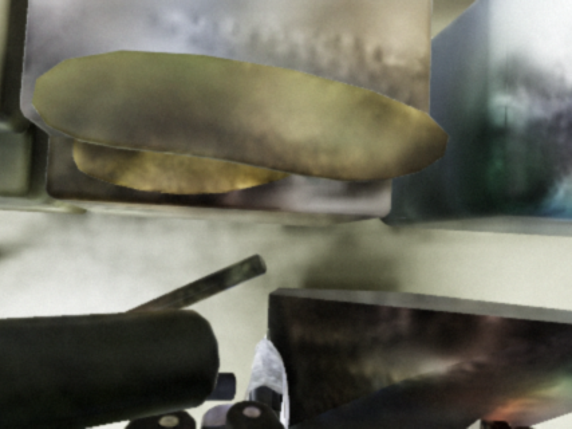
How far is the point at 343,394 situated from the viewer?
12.5cm

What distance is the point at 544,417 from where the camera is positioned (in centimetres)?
12.3

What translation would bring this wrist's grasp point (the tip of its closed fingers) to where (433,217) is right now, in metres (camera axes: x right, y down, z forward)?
(0.042, -0.054, 0.054)

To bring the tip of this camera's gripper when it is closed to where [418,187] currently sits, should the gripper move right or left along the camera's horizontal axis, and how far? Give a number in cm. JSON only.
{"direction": "right", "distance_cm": 3.7}

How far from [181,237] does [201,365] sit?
18.8 centimetres

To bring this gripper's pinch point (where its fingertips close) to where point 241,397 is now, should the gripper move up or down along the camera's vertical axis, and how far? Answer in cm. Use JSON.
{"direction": "down", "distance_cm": 4.2}

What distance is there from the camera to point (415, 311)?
0.379ft

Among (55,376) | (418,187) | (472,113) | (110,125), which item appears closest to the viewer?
(55,376)

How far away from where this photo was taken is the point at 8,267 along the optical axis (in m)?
0.24

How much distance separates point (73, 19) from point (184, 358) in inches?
4.27

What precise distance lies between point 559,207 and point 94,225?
0.21m

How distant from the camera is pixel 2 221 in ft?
0.80

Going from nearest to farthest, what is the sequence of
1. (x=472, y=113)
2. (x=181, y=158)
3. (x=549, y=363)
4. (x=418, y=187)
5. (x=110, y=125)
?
1. (x=549, y=363)
2. (x=110, y=125)
3. (x=181, y=158)
4. (x=472, y=113)
5. (x=418, y=187)

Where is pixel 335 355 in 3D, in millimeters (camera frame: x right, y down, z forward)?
(13, 37, 129)

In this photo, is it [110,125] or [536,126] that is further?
[536,126]

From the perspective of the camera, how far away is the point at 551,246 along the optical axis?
0.30m

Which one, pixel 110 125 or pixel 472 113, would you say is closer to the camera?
pixel 110 125

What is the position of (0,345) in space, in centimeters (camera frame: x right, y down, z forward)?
(-3.7, 1.7, 6.2)

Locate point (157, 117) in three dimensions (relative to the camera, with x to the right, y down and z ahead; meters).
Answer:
(-0.035, -0.026, 0.132)

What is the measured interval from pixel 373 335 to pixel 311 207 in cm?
6.6

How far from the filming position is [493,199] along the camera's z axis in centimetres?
17.0

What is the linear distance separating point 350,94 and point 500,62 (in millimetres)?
65

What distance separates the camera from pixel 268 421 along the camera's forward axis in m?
0.11

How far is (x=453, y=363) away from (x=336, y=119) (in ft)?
0.24

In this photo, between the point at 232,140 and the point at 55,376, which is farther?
the point at 232,140

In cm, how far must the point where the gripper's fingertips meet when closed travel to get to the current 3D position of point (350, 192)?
6.6

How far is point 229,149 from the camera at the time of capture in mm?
135
